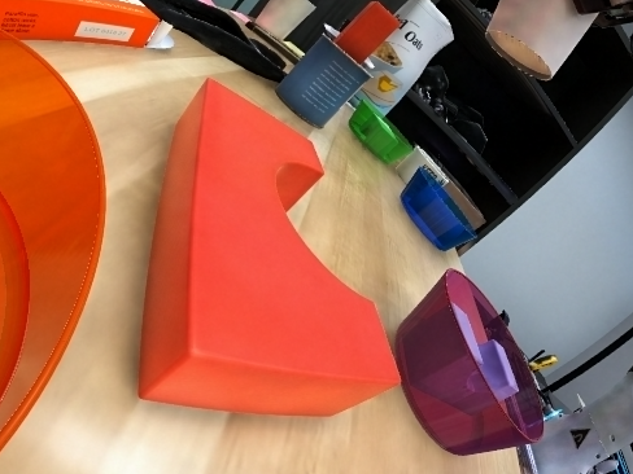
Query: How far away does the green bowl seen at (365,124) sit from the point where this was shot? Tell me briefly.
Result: Depth: 19.4 inches.
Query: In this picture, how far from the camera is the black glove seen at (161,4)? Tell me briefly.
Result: Its depth is about 11.2 inches.
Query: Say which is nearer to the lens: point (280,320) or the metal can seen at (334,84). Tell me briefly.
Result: Point (280,320) is closer to the camera.
